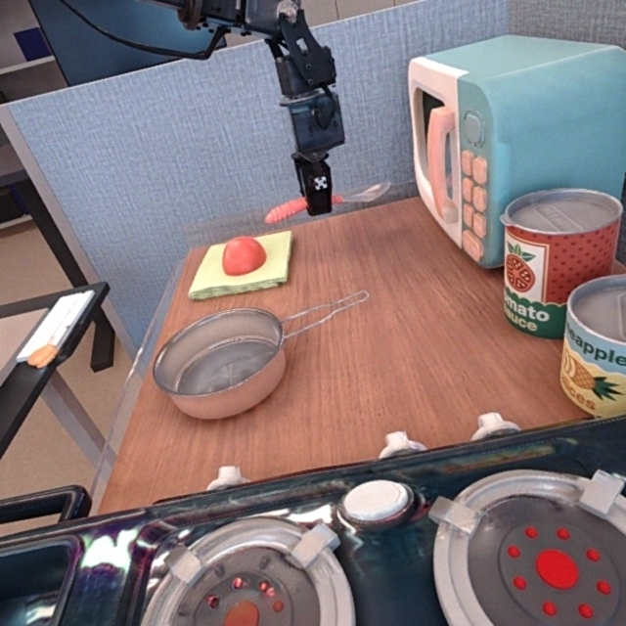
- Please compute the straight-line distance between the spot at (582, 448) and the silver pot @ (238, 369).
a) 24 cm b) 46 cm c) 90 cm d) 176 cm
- a
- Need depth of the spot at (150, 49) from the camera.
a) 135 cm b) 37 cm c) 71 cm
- b
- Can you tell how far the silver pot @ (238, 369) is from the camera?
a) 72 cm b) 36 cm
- b
